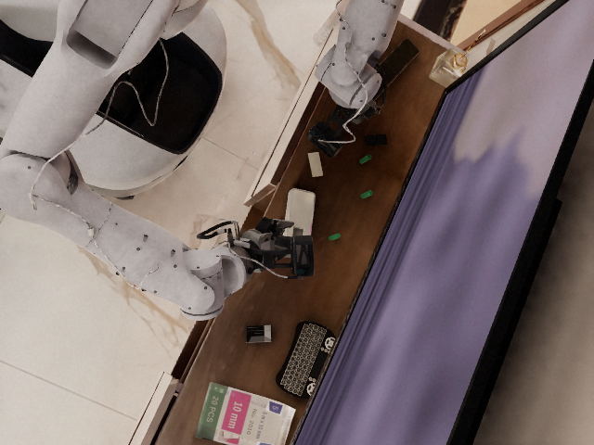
camera distance difference the flat printed rectangle at (220, 423) vs the flat screen tv at (464, 271) (meters): 0.48
camera distance difference pixel (239, 435) vs pixel (328, 414) (meters): 0.25
camera distance difference the black remote control at (397, 59) vs pixel (50, 130) (meters): 0.60
more distant of pixel (498, 71) / pixel (252, 359): pixel (252, 359)
pixel (140, 429) z-depth (meters): 1.44
distance camera to pixel (393, 46) (meters): 1.60
real distance the flat screen tv at (464, 271) to the black remote control at (397, 59) (meters): 0.79
